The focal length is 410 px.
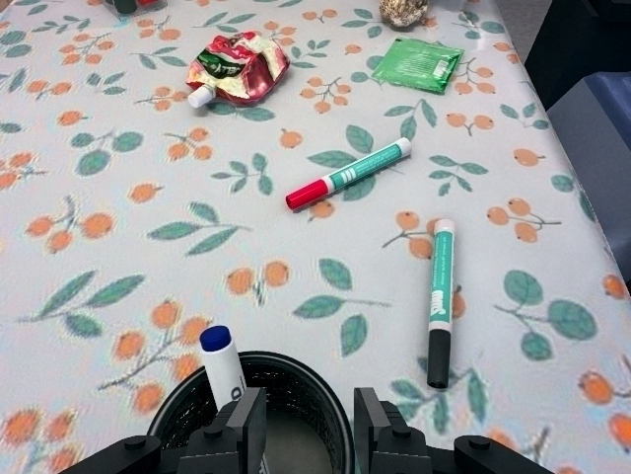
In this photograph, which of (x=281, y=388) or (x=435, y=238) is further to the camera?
(x=435, y=238)

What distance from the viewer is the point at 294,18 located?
58.5 cm

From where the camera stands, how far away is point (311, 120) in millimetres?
450

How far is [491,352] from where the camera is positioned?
297 mm

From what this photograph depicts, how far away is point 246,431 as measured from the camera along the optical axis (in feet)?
0.381

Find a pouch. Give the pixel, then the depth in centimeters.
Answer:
(254, 74), 45.4 centimeters

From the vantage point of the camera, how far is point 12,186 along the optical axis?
0.390 meters

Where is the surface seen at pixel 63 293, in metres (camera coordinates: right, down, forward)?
(-0.198, 0.044, 0.323)

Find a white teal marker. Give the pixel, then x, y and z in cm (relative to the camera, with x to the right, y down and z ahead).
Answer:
(444, 226), at (10.7, -0.9, 34.3)

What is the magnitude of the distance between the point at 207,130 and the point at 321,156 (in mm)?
128

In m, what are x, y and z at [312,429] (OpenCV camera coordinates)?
(-0.002, 0.123, 0.263)

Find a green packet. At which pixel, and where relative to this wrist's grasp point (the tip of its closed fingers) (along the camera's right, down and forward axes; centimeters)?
(405, 65), offset (11.2, -27.4, 35.4)

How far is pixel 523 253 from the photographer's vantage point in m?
0.348

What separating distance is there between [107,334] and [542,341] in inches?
12.58

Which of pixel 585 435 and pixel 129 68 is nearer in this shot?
pixel 585 435

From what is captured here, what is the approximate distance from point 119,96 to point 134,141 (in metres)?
0.086

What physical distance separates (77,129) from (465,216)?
0.407 meters

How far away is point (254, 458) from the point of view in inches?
5.02

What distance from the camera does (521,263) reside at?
0.342 meters
